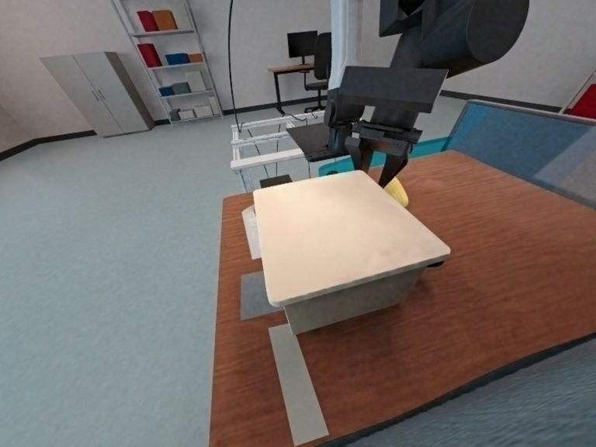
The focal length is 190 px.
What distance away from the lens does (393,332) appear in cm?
19.9

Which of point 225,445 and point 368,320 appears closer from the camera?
point 225,445

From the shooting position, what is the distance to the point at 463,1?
15.7 cm

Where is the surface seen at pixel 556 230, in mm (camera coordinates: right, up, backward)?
(386, -11, -278)

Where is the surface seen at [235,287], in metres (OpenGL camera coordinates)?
(-0.085, -0.087, -0.253)

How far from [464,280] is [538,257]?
11.7 centimetres

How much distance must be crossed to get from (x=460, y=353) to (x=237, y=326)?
0.756ft

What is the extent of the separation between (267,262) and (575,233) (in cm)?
44.5

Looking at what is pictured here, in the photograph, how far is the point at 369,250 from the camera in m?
0.15

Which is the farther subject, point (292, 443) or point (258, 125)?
point (258, 125)

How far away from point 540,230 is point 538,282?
0.369 ft

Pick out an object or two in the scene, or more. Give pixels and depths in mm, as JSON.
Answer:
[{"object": "cream drawer cabinet", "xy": [332, 236], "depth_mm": 169}]

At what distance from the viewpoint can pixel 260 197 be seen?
224mm

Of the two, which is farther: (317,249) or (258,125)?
(258,125)

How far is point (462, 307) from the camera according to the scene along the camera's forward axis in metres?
0.21

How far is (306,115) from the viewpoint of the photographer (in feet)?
2.77

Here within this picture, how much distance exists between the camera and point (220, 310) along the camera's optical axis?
232 mm

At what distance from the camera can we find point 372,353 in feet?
0.61
